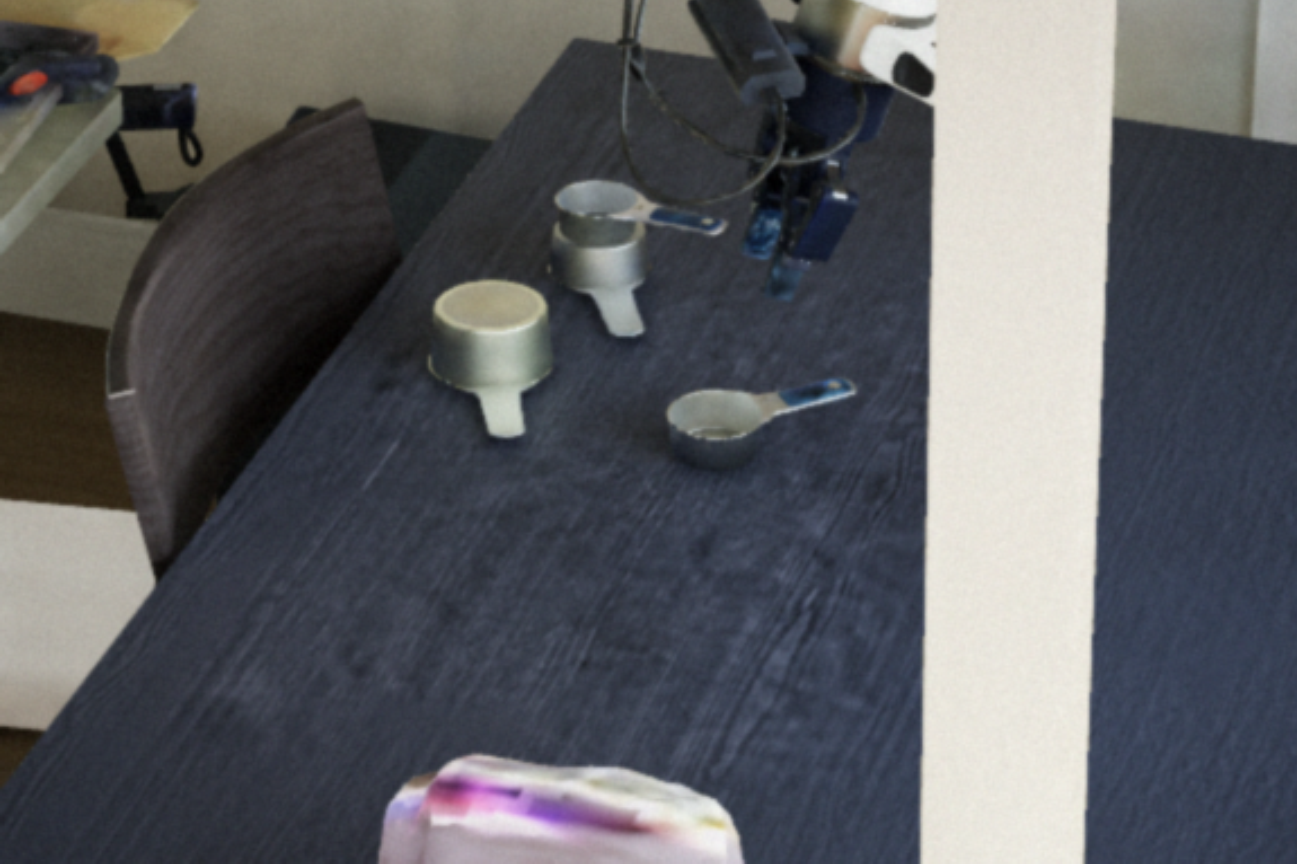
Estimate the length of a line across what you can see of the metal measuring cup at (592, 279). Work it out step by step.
True span ~ 6.6 cm
Edges: (553, 279), (644, 279)
Apparent span = 644 - 553 = 91 px
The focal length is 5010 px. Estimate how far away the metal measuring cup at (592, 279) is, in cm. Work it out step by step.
Depth = focal length * true span / apparent span = 5010 * 6.6 / 91 = 363.4 cm
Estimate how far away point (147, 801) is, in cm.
304.0
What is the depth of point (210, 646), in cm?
319.1
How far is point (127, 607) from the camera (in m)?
4.522
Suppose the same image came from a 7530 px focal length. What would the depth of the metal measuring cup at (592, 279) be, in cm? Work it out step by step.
Depth = focal length * true span / apparent span = 7530 * 6.6 / 91 = 546.1 cm
